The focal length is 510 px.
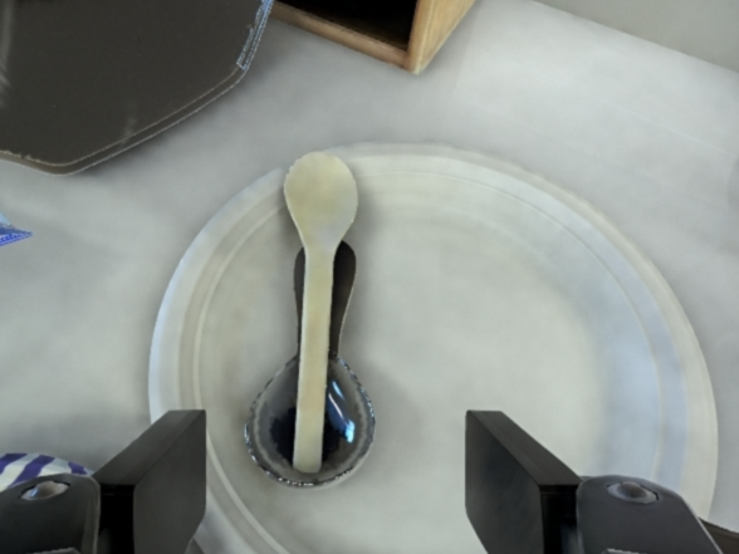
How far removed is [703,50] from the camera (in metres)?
0.352

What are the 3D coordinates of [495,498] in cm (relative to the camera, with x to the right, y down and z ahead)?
(2.1, 3.7, 8.5)

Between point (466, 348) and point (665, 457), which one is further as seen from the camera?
point (466, 348)

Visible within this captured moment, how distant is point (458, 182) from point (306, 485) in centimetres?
16.4

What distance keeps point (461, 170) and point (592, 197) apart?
0.261 feet

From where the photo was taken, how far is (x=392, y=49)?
31.5 centimetres

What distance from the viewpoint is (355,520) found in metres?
0.192

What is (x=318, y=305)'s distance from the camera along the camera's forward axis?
20.8 centimetres

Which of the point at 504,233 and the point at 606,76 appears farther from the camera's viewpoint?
the point at 606,76

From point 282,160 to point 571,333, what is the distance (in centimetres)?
17.2

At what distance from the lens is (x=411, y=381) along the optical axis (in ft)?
0.727

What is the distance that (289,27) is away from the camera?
1.098 ft

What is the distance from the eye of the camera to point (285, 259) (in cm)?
24.4

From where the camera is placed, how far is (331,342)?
21.1 cm

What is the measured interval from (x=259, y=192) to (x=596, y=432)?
7.13 inches

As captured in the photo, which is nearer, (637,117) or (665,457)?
(665,457)

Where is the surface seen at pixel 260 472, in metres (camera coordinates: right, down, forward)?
(-0.043, 0.077, 0.195)

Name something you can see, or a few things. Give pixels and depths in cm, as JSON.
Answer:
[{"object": "cream spoon", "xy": [331, 211], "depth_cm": 24.4}]
